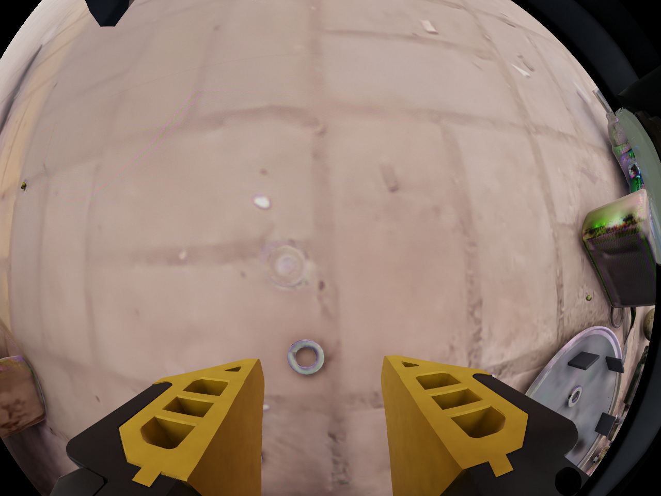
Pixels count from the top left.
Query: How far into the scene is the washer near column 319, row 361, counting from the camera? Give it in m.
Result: Roughly 0.148 m from the viewpoint.
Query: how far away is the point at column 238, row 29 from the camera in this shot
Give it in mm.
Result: I'd estimate 185 mm.
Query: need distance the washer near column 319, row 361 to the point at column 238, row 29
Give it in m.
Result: 0.300 m or so.
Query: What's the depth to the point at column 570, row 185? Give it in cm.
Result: Roughly 17.6 cm from the viewpoint.
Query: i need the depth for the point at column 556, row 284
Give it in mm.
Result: Somewhere near 163 mm.
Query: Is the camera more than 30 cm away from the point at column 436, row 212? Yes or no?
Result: No
